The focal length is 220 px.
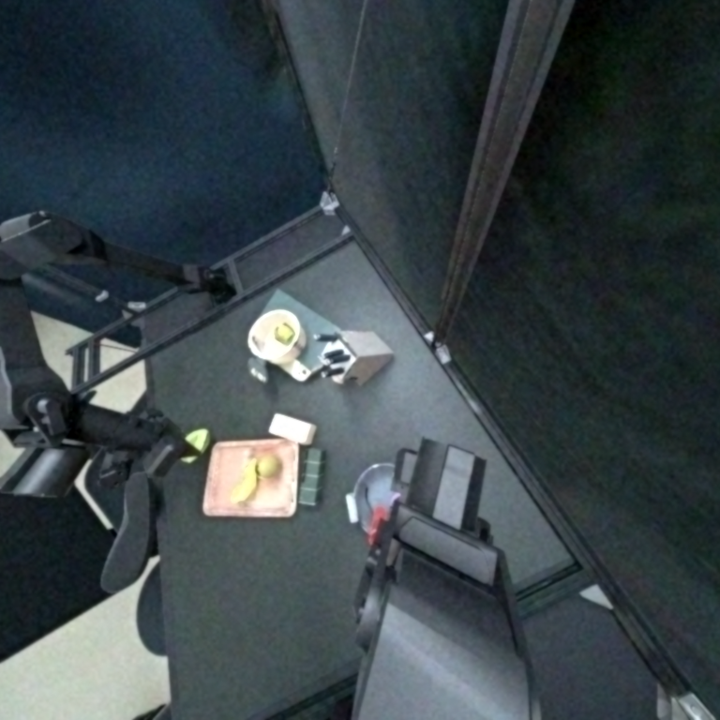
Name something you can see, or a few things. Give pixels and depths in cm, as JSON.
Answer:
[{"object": "dark green striped block", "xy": [313, 469], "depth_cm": 44.6}, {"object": "white box", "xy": [277, 427], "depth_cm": 49.0}, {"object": "knife block", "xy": [370, 362], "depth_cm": 45.2}, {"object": "cream container", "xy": [284, 355], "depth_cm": 49.7}, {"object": "yellow produce", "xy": [242, 491], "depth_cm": 46.2}]

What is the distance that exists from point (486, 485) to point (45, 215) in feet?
2.675

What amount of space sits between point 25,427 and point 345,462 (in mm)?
463

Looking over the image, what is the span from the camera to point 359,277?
620mm

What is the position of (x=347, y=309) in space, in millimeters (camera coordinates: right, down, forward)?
(-34, -134, 595)

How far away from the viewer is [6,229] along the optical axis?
0.312 meters

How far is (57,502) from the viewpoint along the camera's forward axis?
74.7 cm

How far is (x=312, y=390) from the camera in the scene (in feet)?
1.774

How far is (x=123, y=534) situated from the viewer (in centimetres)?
60.6

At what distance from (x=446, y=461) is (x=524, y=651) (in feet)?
0.290

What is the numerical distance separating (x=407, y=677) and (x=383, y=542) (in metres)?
0.050

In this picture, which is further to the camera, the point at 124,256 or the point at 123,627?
the point at 123,627

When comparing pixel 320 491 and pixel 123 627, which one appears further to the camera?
pixel 123 627

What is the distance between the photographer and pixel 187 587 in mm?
457

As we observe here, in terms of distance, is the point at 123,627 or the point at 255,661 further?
the point at 123,627

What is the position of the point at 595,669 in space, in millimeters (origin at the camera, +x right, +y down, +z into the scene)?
(336, 442, 317)

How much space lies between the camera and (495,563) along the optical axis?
0.468 ft

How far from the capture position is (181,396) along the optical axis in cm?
61.5
